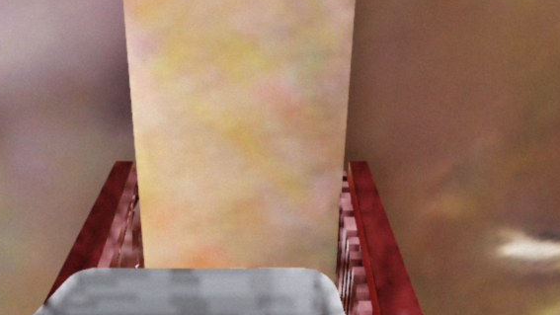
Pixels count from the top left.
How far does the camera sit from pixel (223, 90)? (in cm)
11.7
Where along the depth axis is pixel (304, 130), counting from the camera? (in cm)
12.1
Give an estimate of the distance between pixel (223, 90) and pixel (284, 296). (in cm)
7.6
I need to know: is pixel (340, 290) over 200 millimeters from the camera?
No.
